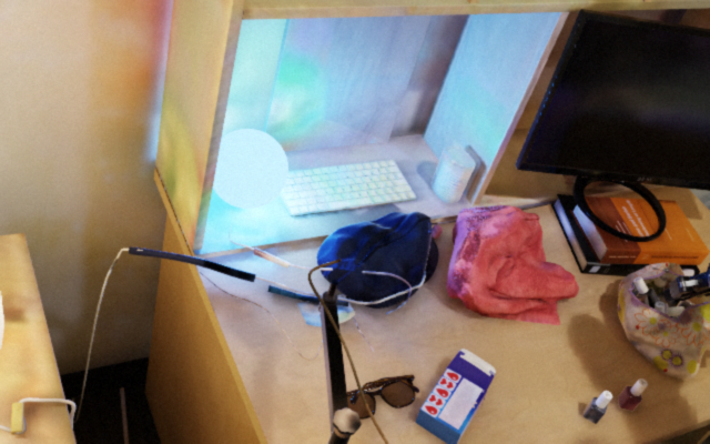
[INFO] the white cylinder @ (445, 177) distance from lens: 1.63 meters.
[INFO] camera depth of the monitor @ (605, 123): 1.52 meters.
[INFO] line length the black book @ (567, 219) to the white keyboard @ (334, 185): 0.50 meters.
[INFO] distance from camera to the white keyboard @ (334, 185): 1.60 meters.
